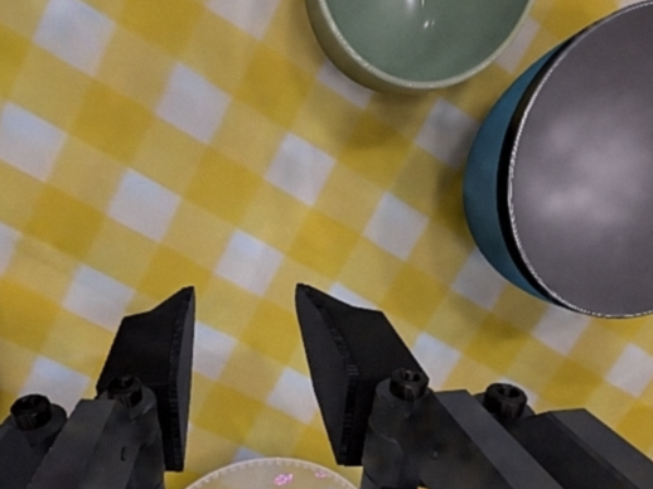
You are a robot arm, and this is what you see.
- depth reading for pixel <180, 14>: 23.1 cm
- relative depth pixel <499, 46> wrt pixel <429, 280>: -5.3 cm
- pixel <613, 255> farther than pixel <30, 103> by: 6.7 cm
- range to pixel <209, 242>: 23.9 cm
